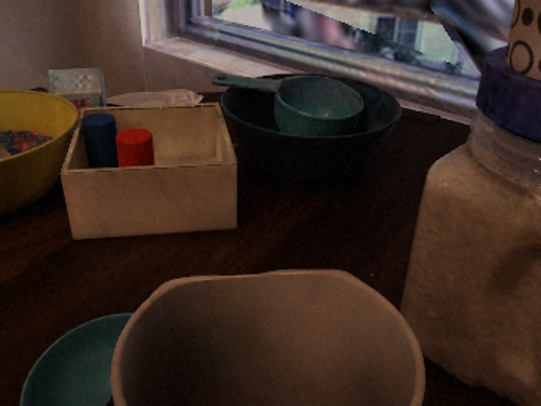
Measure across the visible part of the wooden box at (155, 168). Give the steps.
True size ≈ 13.1 cm
Edges: (60, 175), (236, 163)
Size in the image = √((236 − 60)² + (175 − 163)²) = 176 px
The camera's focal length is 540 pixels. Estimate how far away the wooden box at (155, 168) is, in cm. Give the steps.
Depth = focal length × true size ÷ size in the image = 540 × 13.1 ÷ 176 = 40.2 cm
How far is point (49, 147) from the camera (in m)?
0.434
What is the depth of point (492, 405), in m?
0.301
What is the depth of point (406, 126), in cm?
64.5
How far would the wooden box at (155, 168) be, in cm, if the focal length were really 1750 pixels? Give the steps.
Depth = focal length × true size ÷ size in the image = 1750 × 13.1 ÷ 176 = 130.3 cm
